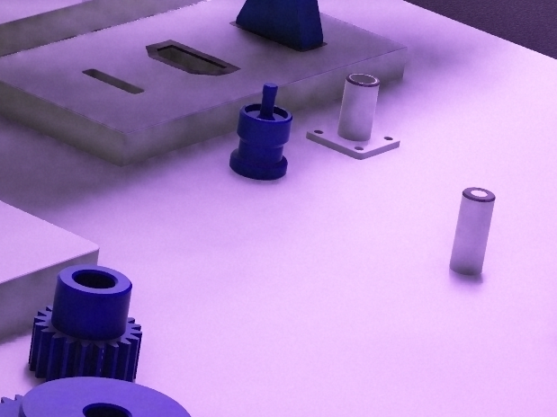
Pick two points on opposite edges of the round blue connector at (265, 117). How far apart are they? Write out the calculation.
Physical size ≈ 2.3 cm
Edge pixels: (255, 179), (271, 82)
Apparent size = sqrt((271 - 255)^2 + (179 - 82)^2) = 98 px
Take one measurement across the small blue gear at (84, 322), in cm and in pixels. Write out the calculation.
Physical size ≈ 2.2 cm
Edge pixels: (33, 322), (135, 323)
Apparent size = sqrt((135 - 33)^2 + (323 - 322)^2) = 102 px
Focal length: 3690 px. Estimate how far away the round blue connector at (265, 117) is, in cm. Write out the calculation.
Distance from the camera = focal length * physical size / apparent size = 3690 * 2.3 / 98 = 86.6 cm
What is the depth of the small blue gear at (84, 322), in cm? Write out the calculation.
Distance from the camera = focal length * physical size / apparent size = 3690 * 2.2 / 102 = 79.6 cm
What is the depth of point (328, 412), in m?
0.76
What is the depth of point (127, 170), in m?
0.87
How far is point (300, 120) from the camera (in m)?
0.92
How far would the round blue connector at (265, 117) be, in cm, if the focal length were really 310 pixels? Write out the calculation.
Distance from the camera = focal length * physical size / apparent size = 310 * 2.3 / 98 = 7.3 cm
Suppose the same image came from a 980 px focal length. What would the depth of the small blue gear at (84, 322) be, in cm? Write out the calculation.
Distance from the camera = focal length * physical size / apparent size = 980 * 2.2 / 102 = 21.1 cm
